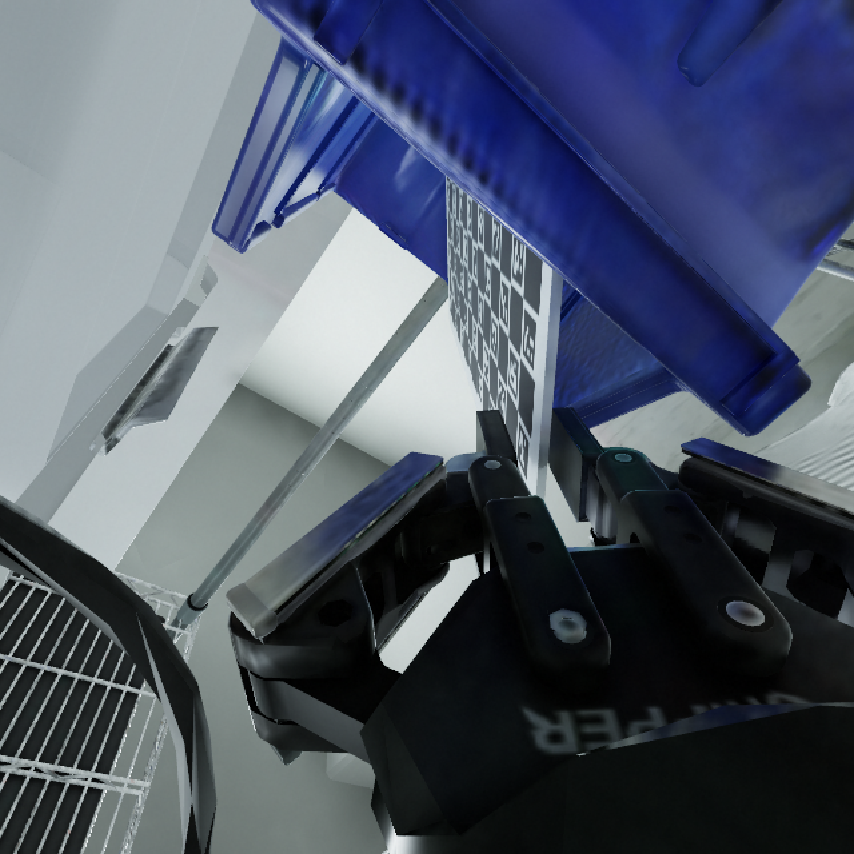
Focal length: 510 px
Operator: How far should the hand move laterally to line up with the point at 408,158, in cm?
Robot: 4.2 to the left
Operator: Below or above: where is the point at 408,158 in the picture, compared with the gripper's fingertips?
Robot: above
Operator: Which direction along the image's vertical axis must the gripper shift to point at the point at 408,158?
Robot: up
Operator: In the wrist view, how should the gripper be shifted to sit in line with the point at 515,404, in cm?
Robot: 0.0 to the left, 0.6 up
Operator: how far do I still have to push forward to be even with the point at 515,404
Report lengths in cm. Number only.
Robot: 1.4
